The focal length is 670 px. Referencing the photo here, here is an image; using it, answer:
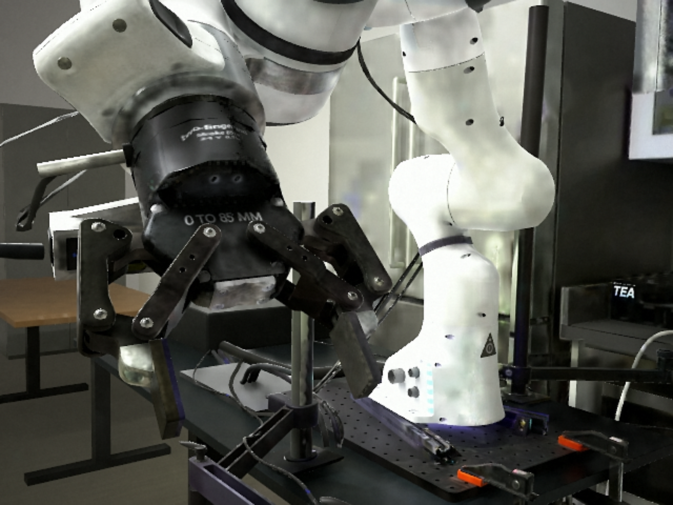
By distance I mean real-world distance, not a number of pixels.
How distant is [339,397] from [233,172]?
2.927 ft

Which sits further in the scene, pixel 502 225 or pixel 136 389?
pixel 136 389

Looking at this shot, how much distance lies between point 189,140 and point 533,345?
5.262 feet

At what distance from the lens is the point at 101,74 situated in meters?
0.33

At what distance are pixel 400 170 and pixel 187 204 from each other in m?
0.71

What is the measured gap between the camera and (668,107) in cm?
179.2

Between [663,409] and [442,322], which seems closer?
[442,322]

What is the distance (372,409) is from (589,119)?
1187mm

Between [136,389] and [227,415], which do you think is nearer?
[227,415]

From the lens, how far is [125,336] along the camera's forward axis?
286 millimetres

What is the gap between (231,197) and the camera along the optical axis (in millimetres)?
345

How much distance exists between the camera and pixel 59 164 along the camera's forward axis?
344mm

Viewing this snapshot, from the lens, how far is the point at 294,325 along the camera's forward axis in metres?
0.88

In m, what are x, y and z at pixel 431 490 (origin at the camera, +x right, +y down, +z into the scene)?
(0.119, 0.297, 0.834)

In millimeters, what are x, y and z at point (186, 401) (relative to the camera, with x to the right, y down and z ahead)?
(-263, 261, 1173)

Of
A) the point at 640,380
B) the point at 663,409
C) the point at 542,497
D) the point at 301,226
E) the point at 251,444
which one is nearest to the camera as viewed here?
the point at 301,226

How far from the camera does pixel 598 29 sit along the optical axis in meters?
1.85

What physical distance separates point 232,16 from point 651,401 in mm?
1663

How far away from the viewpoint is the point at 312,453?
911 mm

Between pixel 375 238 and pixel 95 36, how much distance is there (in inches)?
76.69

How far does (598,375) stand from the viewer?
47.93 inches

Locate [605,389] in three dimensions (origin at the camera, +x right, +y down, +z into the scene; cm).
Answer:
(73.7, 37.7, 183.4)

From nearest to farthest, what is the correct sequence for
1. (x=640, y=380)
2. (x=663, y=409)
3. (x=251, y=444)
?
(x=251, y=444)
(x=640, y=380)
(x=663, y=409)
